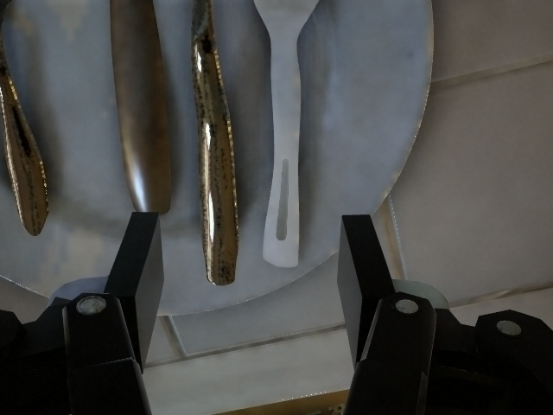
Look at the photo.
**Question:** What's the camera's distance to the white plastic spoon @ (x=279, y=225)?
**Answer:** 25.5 cm

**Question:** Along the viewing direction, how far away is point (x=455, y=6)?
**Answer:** 24.0 cm

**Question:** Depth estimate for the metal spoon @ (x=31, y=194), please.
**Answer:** 25.6 cm

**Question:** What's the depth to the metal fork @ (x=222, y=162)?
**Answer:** 24.6 cm

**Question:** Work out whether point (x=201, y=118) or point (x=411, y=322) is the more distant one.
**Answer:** point (x=201, y=118)

